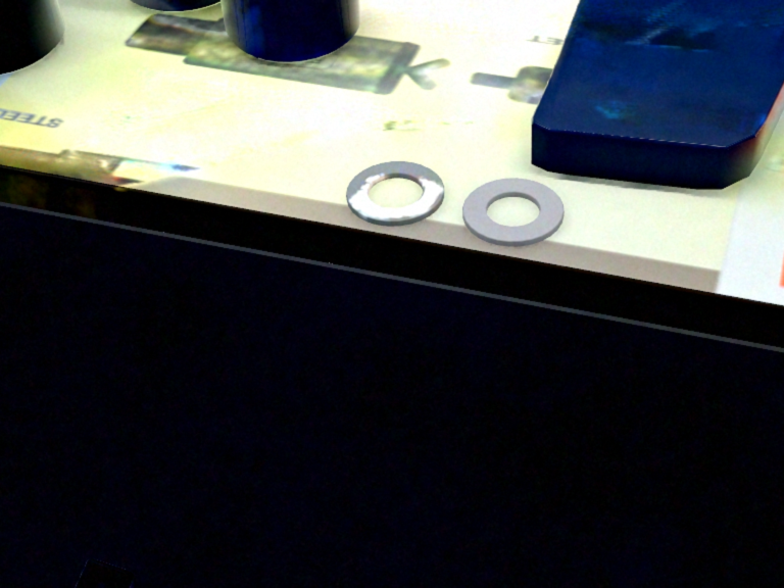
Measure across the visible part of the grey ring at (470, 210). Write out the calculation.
Real size ≈ 5.8 cm
Edge pixels: (462, 212), (564, 212)
Apparent size = 564 - 462 = 102 px
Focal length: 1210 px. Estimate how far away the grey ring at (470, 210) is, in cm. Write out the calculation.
Depth = focal length × real size / apparent size = 1210 × 5.8 / 102 = 68.8 cm
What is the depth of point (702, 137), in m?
0.697
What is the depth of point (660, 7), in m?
0.805
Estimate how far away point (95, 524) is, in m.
1.452
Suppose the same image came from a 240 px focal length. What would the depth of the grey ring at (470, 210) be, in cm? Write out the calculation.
Depth = focal length × real size / apparent size = 240 × 5.8 / 102 = 13.6 cm
